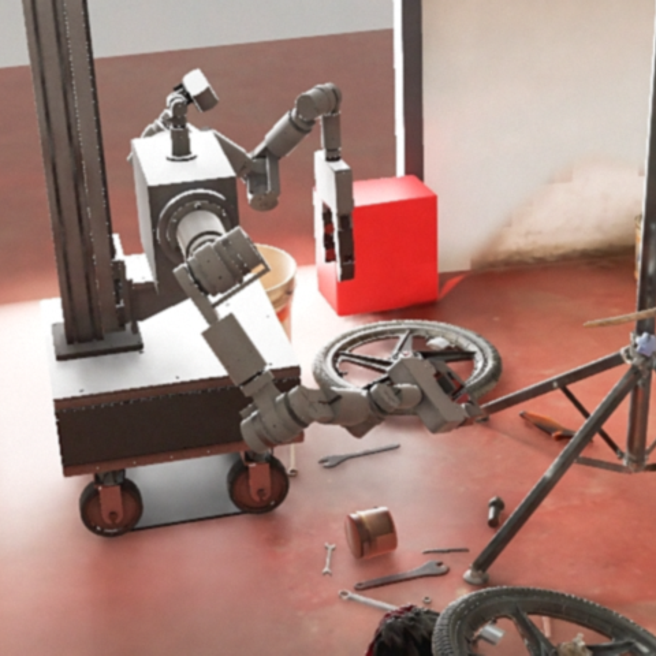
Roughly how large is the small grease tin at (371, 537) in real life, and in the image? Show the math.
Actual size ≈ 9.4 cm
Endpoints: (367, 511), (374, 556)
Size in pixels = sqrt((374 - 367)^2 + (556 - 511)^2) = 46 px
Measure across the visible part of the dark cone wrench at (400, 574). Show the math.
Actual size ≈ 19.8 cm
Endpoints: (356, 583), (448, 566)
Size in pixels = sqrt((448 - 356)^2 + (583 - 566)^2) = 94 px
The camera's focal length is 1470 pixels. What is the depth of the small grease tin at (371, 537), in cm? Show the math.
Distance = focal length * actual size / size in pixels = 1470 * 9.4 / 46 = 300.4 cm
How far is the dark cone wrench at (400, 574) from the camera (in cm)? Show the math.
Distance = focal length * actual size / size in pixels = 1470 * 19.8 / 94 = 309.6 cm
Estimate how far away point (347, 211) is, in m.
3.60
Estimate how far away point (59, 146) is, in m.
2.99
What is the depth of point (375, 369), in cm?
386.7
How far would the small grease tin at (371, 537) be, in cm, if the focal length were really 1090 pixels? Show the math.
Distance = focal length * actual size / size in pixels = 1090 * 9.4 / 46 = 222.7 cm
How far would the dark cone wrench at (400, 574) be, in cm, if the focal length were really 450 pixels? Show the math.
Distance = focal length * actual size / size in pixels = 450 * 19.8 / 94 = 94.8 cm
